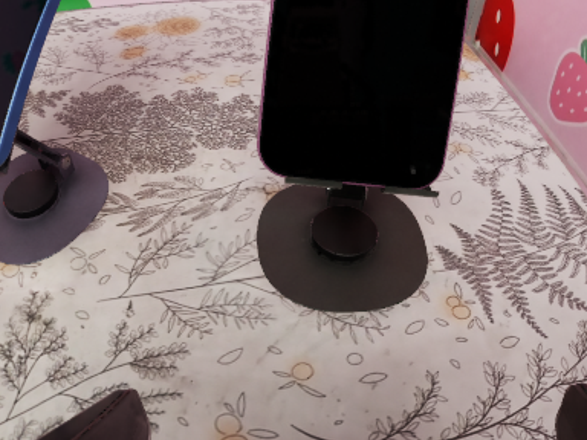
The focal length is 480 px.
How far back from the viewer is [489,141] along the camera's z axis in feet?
0.982

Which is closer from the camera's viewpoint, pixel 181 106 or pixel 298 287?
pixel 298 287

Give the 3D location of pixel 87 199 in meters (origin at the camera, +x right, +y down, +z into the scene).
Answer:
(-0.110, -0.010, 0.242)

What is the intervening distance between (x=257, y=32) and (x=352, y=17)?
0.800 feet

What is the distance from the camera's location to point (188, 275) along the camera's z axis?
8.51 inches

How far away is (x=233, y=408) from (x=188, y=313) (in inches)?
1.85

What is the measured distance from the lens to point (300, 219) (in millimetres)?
241

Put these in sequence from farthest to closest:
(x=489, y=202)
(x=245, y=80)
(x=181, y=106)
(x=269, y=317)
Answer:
(x=245, y=80) > (x=181, y=106) > (x=489, y=202) > (x=269, y=317)

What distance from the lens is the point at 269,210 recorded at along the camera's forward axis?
0.244 m

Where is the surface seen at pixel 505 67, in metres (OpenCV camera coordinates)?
(0.220, -0.159, 0.451)

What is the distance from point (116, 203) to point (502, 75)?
1.335ft

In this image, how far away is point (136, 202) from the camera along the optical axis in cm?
24.4

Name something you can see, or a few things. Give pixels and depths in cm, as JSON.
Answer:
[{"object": "dark phone stand", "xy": [332, 248], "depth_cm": 22.1}, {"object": "pink phone", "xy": [404, 17], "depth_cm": 15.6}, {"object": "grey phone stand", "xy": [6, 228], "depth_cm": 22.4}]

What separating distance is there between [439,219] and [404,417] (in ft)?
0.371

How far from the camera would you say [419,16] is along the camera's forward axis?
156 mm

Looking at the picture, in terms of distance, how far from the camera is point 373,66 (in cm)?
16.3

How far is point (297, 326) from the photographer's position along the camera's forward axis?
0.202 metres

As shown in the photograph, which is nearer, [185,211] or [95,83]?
[185,211]
